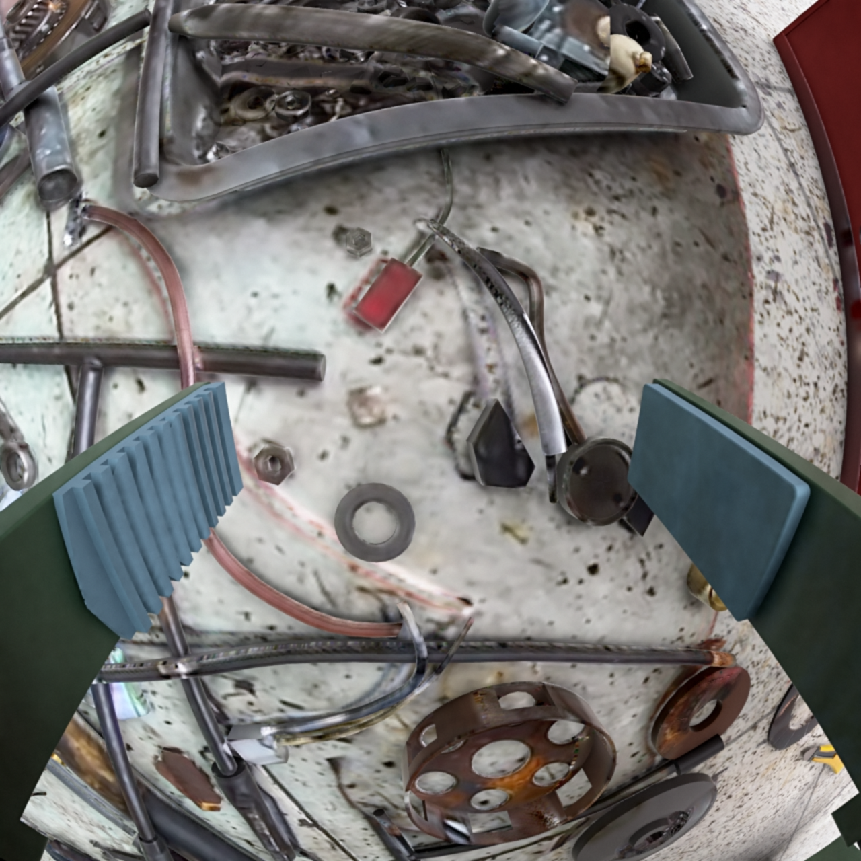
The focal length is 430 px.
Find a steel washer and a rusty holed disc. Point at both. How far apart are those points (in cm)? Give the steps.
Steel washer: pixel (385, 554), depth ≈ 15.1 cm
Rusty holed disc: pixel (473, 730), depth ≈ 13.6 cm
Gap in the image plane ≈ 7.7 cm
Depth gap = 15.1 - 13.6 = 1.5 cm
Distance = √(gap in the image plane² + depth gap²) = √(7.7² + 1.5²) = 7.8 cm
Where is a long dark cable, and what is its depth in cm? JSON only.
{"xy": [183, 665], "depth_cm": 12.8}
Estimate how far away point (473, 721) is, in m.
0.14
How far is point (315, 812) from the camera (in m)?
0.16
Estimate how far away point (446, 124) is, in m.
0.10
